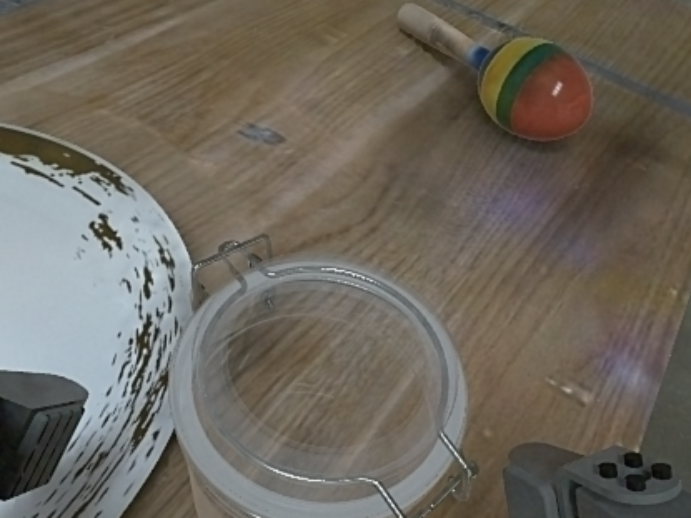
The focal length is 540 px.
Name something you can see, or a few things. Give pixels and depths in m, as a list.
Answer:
- clear jar (352, 350): 0.137 m

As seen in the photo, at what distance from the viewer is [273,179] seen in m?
0.315

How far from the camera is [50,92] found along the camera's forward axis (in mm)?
335

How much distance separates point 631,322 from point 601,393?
0.054 m

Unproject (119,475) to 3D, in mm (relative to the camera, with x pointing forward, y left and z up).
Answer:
(179, 77, -74)

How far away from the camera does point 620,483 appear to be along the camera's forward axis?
11.0cm

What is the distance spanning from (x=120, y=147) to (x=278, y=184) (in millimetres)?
90

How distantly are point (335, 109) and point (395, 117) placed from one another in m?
0.041

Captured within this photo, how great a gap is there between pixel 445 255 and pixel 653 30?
40.6cm

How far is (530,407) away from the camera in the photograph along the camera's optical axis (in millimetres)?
240

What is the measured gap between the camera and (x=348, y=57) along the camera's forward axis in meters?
0.419

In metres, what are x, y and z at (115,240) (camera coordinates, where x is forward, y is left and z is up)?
(0.255, 0.107, 0.007)

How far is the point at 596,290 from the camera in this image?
29.6 centimetres

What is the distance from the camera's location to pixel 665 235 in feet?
1.109

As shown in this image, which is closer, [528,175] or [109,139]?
[109,139]

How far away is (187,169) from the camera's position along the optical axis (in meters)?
0.309

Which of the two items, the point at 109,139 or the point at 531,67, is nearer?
the point at 109,139

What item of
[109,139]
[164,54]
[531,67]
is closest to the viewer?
[109,139]
